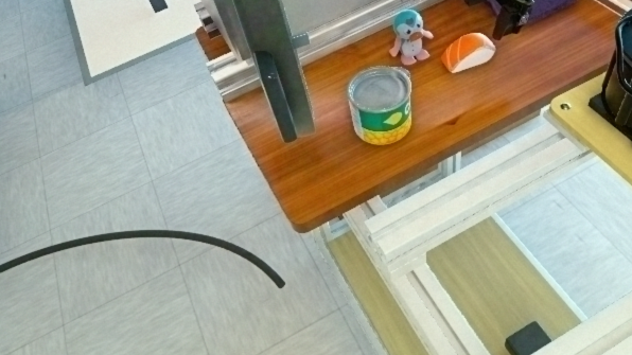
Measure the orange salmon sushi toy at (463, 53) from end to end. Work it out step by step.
Physical size ≈ 5.7 cm
Edge pixels: (444, 64), (490, 40)
Size in the image = √((490 - 444)² + (64 - 40)²) = 52 px
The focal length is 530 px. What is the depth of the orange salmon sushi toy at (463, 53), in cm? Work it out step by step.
Depth = focal length · physical size / size in the image = 530 · 5.7 / 52 = 58.1 cm
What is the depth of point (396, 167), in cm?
53.7
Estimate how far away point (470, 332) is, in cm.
44.1
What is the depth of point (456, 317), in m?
0.450
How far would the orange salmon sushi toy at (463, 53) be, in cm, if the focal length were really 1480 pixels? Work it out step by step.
Depth = focal length · physical size / size in the image = 1480 · 5.7 / 52 = 162.2 cm
